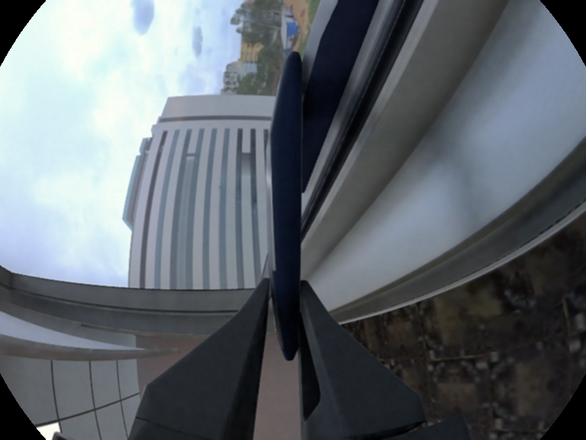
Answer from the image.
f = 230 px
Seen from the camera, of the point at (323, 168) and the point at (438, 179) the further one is the point at (323, 168).
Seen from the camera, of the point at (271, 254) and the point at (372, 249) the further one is the point at (372, 249).
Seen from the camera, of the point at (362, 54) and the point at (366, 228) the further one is the point at (366, 228).
